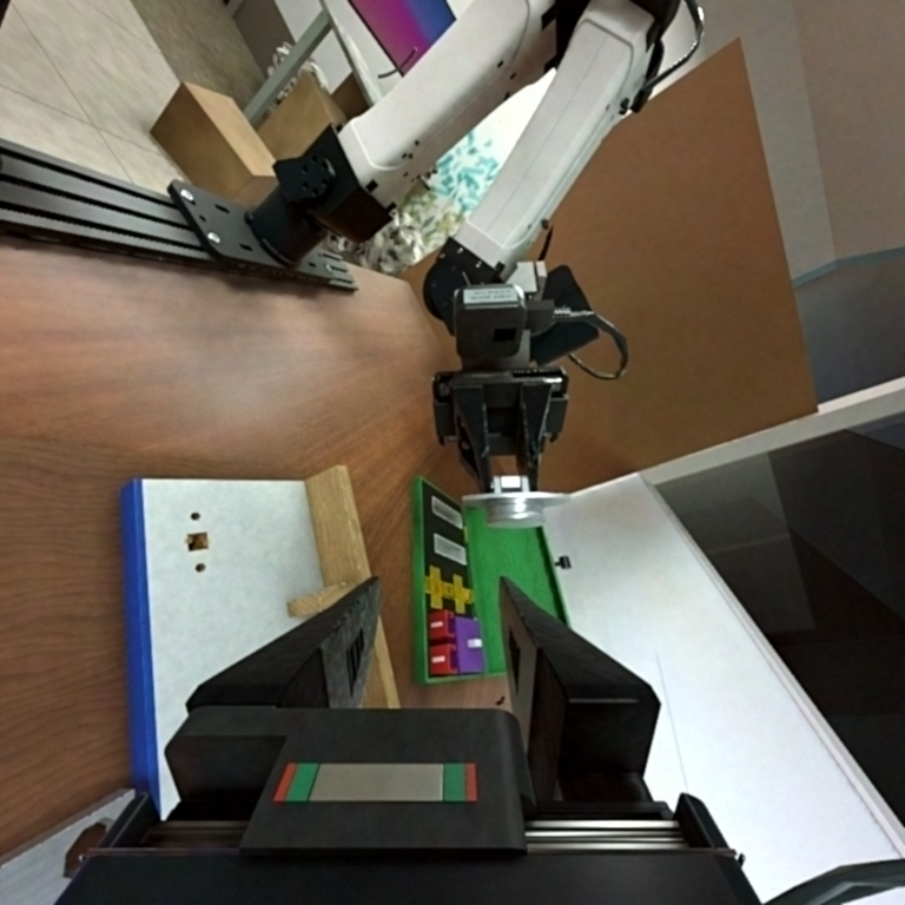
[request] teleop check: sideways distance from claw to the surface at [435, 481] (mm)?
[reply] 26 millimeters to the left
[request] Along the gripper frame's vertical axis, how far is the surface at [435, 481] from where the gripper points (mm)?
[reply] 105 millimeters down
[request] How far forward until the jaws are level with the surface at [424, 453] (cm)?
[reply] 44.0 centimeters
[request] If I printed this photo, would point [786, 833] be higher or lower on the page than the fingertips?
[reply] lower
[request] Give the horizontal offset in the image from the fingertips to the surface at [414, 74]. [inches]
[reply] 1.1 inches to the left
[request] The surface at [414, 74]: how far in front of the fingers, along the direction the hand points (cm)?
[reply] 23.0 centimeters
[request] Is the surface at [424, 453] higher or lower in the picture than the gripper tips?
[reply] higher
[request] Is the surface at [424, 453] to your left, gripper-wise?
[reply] yes
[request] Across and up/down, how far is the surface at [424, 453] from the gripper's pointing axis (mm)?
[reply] 46 millimeters to the left, 56 millimeters down
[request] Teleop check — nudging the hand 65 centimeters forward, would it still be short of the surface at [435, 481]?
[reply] no
